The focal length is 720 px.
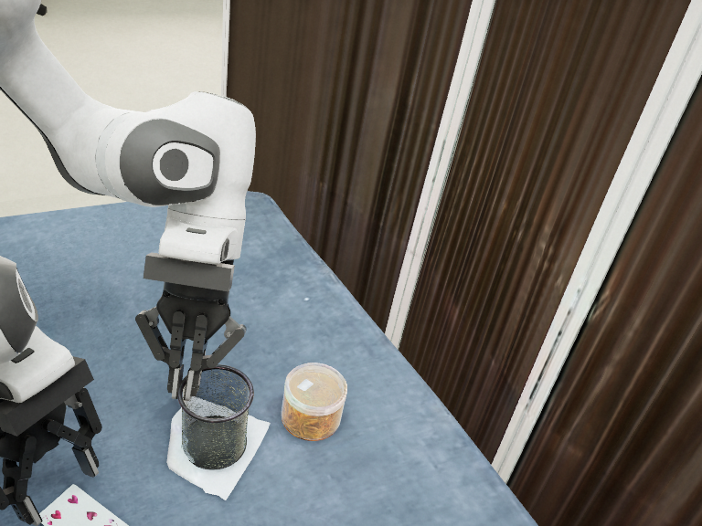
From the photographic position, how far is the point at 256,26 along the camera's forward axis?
153.4cm

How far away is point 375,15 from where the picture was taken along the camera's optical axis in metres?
1.37

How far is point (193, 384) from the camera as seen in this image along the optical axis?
33.08 inches

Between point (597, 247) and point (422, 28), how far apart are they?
1.916 feet

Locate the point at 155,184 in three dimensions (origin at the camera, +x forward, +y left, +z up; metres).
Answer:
(0.706, 0.192, 0.078)

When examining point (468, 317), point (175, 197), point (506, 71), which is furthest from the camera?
point (468, 317)

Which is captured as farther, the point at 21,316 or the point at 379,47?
the point at 379,47

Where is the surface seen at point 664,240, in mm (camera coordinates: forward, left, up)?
(905, -396, 28)

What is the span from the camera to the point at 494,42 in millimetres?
1232

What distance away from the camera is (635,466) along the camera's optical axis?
42.76 inches

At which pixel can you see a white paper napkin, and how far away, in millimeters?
(208, 478), 864 millimeters

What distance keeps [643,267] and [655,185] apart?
0.378ft

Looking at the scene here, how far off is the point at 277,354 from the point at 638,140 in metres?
0.57

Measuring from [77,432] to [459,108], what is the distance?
0.90 meters

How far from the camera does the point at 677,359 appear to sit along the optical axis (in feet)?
3.17

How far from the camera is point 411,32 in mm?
1342

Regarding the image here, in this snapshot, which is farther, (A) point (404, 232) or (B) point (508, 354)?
(A) point (404, 232)

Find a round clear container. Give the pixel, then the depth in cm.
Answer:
[299, 425], 91.8 cm

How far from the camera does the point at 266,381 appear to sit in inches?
39.55
